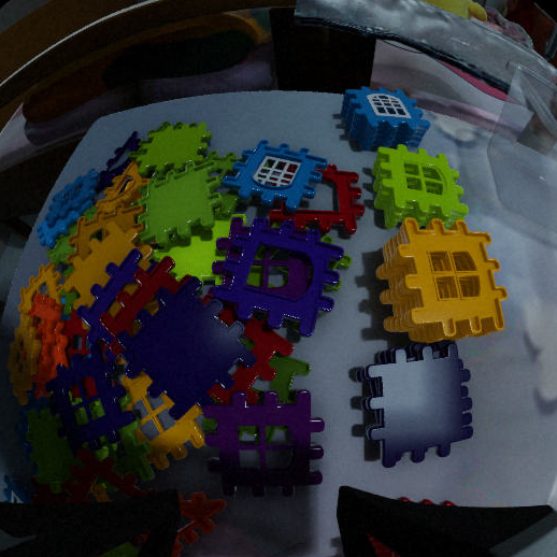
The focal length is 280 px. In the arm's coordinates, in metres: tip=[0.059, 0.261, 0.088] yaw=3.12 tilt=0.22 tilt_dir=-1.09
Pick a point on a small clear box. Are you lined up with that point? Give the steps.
Small clear box: pixel (548, 191)
Where the gripper would land: (267, 481)
Gap right in the image ≈ 0.187 m
Gap up in the image ≈ 0.148 m
Image right, in the arm's axes = (cos(yaw), sin(yaw)) = (cos(3.12), sin(3.12)) = (-1.000, 0.022)
Image up, in the arm's axes = (-sin(yaw), cos(yaw)) = (-0.022, -1.000)
Move = gap right × image right + gap up × image up = 0.187 × (-1.000, 0.022) + 0.148 × (-0.022, -1.000) = (-0.190, -0.144) m
Goal = tip + move = (0.059, 0.261) + (-0.190, -0.144) = (-0.131, 0.117) m
Length of the move = √((-0.190)² + (-0.144)²) = 0.238 m
Lined up (within 0.02 m)? 0.238 ≥ 0.02, so no
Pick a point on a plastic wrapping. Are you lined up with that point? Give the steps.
Plastic wrapping: pixel (432, 38)
Where the gripper would land: (267, 481)
Gap right in the image ≈ 0.146 m
Gap up in the image ≈ 0.303 m
Image right, in the arm's axes = (cos(yaw), sin(yaw)) = (cos(3.12), sin(3.12)) = (-1.000, 0.022)
Image up, in the arm's axes = (-sin(yaw), cos(yaw)) = (-0.022, -1.000)
Move = gap right × image right + gap up × image up = 0.146 × (-1.000, 0.022) + 0.303 × (-0.022, -1.000) = (-0.153, -0.300) m
Goal = tip + move = (0.059, 0.261) + (-0.153, -0.300) = (-0.094, -0.039) m
Length of the move = √((-0.153)² + (-0.300)²) = 0.337 m
Lined up (within 0.02 m)? 0.337 ≥ 0.02, so no
